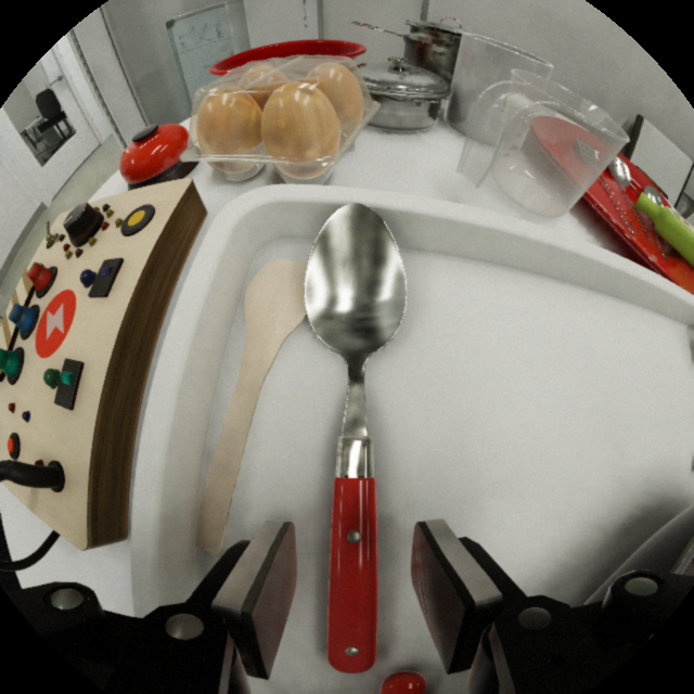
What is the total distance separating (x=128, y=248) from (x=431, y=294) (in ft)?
0.496

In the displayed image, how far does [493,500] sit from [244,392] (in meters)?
0.108

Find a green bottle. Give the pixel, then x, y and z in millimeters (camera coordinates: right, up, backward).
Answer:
(640, 205), at (314, 151, -167)

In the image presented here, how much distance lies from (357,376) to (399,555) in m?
0.071

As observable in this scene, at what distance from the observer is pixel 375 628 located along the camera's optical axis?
0.224 ft

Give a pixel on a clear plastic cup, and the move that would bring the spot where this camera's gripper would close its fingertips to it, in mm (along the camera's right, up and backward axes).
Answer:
(526,140), offset (99, 170, -49)

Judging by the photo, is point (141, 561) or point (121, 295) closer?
point (141, 561)

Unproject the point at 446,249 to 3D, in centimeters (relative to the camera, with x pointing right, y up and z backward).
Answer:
(4.8, 4.7, -13.0)

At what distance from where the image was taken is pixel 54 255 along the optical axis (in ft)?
0.380

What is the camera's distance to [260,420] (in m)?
0.106

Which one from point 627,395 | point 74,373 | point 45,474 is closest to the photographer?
point 45,474

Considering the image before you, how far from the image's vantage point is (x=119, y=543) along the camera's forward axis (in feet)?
0.281

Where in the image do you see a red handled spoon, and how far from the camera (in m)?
[365, 273], 0.119 m

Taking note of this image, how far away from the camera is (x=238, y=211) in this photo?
4.42 inches

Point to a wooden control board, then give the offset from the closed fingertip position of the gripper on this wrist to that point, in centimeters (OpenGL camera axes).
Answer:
(117,286), offset (-10.8, 8.1, -4.0)

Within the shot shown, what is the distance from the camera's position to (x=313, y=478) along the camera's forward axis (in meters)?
0.098

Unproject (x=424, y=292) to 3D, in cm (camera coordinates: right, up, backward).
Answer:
(3.5, 2.5, -12.6)

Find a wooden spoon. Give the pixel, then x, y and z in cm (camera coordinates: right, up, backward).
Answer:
(270,286), at (-3.4, 2.7, -12.4)

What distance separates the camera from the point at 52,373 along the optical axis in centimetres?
8.3

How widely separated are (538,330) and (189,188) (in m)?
0.198

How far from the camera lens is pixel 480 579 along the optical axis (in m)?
0.034

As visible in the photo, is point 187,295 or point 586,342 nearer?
point 187,295
